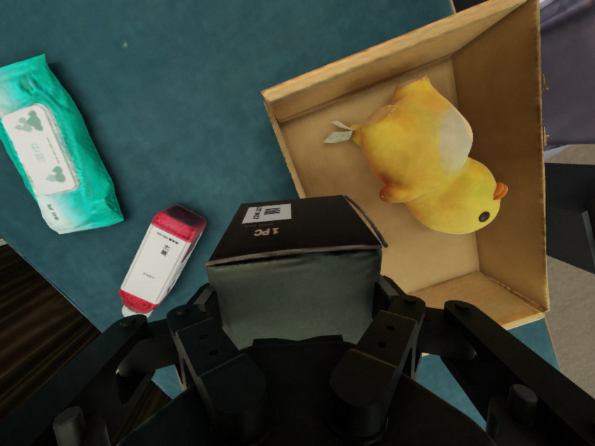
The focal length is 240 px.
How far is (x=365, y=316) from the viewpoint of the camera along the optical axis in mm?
129

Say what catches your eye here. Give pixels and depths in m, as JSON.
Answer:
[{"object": "yellow plush duck", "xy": [465, 191], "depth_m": 0.264}, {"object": "red drink bottle", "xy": [165, 244], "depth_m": 0.312}]

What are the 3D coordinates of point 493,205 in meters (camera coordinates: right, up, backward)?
(0.227, 0.020, -0.272)

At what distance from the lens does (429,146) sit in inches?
9.14

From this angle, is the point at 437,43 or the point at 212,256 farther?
the point at 437,43

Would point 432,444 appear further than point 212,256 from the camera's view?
No

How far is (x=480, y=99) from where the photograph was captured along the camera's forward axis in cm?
29.3

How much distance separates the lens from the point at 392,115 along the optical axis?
22.9 centimetres

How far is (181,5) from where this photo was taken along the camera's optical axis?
287 millimetres

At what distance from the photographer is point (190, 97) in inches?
12.44

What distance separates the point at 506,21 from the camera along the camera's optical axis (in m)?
0.235

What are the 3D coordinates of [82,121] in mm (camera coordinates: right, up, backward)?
(-275, 130, -307)

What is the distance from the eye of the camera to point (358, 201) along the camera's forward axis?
36.4cm

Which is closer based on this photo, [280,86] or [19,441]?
[19,441]

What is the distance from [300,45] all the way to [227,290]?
32.3 cm

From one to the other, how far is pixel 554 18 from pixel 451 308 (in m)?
0.553

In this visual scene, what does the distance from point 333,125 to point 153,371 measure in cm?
32.4

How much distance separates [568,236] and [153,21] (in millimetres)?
752
